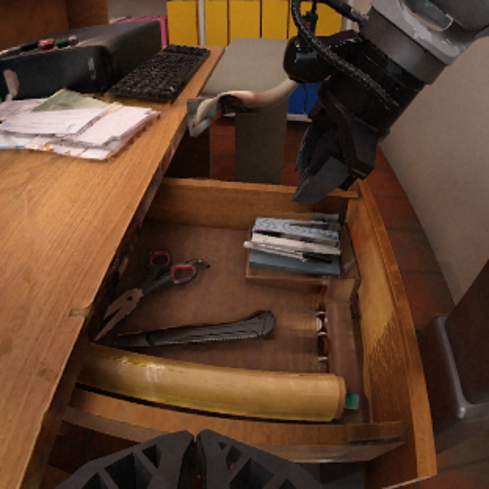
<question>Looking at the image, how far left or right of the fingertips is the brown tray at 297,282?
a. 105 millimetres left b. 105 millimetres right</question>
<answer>b</answer>
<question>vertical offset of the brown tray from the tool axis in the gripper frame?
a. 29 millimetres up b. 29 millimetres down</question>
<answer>a</answer>
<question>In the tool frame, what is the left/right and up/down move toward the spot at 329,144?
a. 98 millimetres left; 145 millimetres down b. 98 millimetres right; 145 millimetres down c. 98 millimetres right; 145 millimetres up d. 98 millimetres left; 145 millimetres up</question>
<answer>c</answer>
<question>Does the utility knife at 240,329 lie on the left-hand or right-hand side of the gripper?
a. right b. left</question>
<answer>a</answer>
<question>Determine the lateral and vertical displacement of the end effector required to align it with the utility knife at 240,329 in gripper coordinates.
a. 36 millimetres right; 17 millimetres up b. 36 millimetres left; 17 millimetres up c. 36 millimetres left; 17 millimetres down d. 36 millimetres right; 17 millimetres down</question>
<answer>d</answer>
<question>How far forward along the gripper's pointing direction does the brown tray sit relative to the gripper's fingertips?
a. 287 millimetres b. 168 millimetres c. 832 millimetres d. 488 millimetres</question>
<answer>a</answer>
